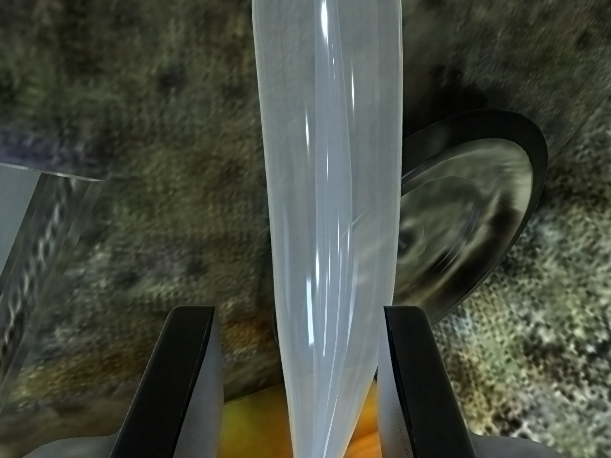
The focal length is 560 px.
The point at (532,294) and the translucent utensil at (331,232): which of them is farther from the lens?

The point at (532,294).

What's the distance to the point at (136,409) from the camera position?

2.5 in.

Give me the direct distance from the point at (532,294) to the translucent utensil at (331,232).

4.3 in.

